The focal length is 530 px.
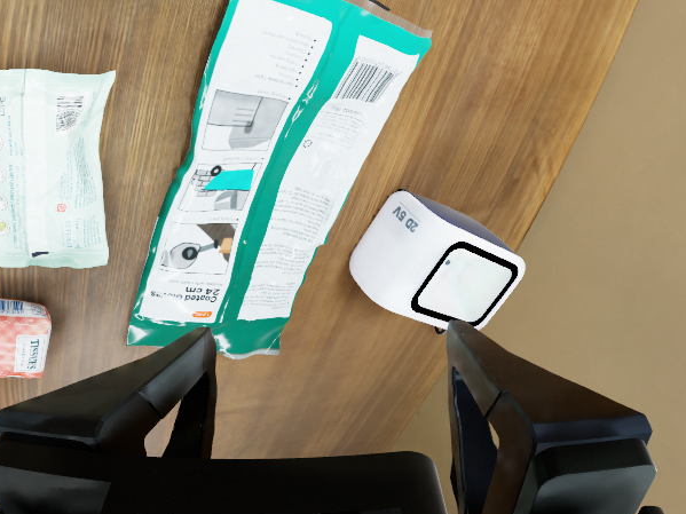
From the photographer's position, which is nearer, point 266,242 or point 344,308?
point 266,242

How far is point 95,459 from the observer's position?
6.9 centimetres

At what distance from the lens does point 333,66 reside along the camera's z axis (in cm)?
30.2

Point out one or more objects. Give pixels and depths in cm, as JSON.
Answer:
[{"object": "barcode scanner", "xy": [438, 282], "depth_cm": 46.6}, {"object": "green white packet", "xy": [276, 101], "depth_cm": 30.7}]

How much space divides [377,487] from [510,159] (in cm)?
46.6

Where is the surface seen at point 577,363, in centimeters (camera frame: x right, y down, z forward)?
(26.3, 12.5, 55.5)

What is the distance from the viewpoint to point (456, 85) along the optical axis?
0.390m

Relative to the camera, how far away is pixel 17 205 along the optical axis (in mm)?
252

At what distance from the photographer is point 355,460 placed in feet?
0.235

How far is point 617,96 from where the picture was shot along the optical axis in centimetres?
48.6

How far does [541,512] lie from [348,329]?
1.506 feet

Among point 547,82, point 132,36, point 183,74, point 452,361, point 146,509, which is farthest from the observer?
point 547,82

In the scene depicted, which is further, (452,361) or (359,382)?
(359,382)

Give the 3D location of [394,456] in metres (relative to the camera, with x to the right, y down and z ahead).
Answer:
(0.007, 0.029, 0.072)

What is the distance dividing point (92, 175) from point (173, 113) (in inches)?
2.36

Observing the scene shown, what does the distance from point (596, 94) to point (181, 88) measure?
1.404 feet

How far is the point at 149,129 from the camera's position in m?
0.290

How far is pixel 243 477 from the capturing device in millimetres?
68
